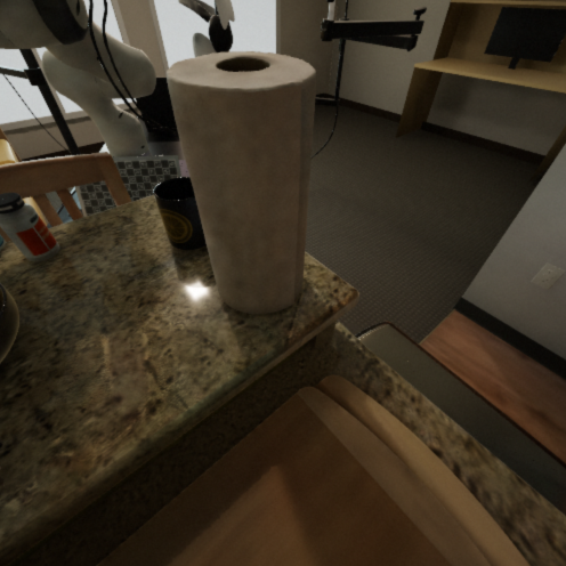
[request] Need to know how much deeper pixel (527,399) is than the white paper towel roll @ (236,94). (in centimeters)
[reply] 109 cm.
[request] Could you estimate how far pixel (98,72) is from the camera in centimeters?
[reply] 65 cm.
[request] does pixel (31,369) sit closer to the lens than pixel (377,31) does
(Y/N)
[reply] Y.
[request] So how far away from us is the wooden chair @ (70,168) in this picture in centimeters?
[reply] 63 cm.
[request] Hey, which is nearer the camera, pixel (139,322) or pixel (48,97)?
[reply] Pixel (139,322).
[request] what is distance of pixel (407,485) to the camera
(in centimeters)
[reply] 34 cm.
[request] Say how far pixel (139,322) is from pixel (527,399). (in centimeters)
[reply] 166 cm.
